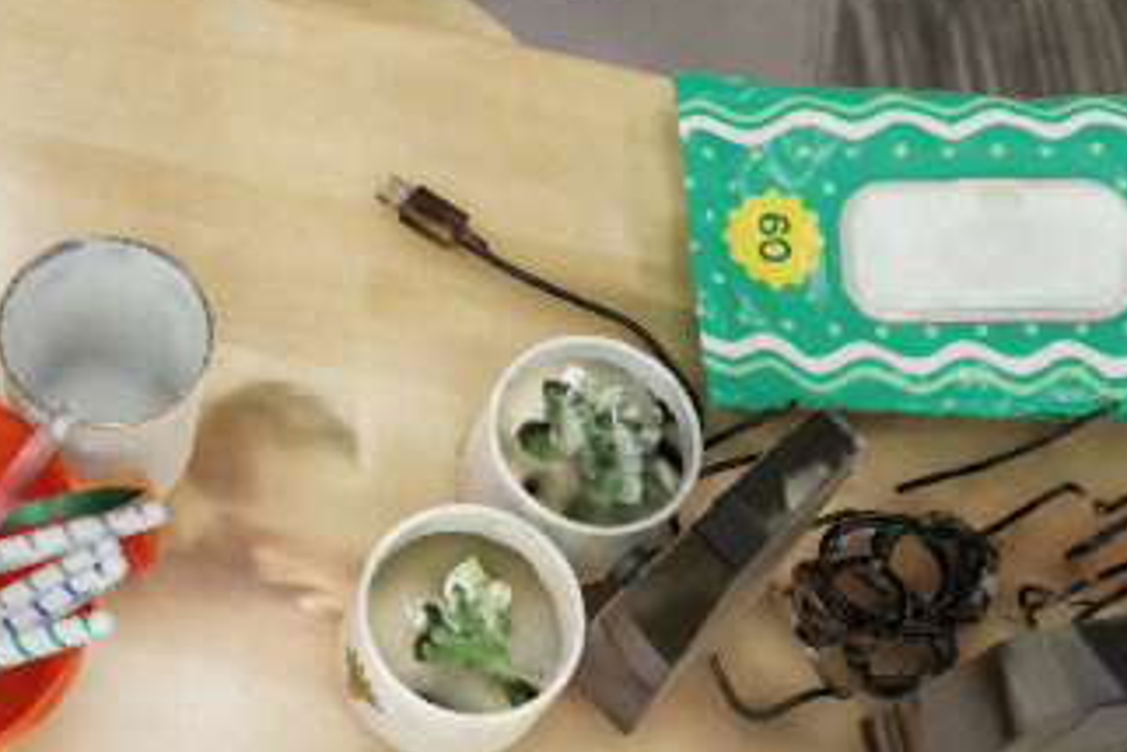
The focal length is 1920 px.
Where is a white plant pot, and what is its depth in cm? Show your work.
Position in the image: (463, 627)
Edge pixels: (401, 751), (518, 517)
Apparent span = sqrt((518 - 401)**2 + (751 - 517)**2) = 262 px
True span ~ 9.4 cm
Distance from the camera = focal length * true span / apparent span = 1920 * 9.4 / 262 = 68.9 cm
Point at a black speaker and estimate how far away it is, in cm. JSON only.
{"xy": [666, 603], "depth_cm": 62.3}
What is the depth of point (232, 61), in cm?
82.3
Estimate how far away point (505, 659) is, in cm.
67.4
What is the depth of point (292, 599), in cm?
72.2
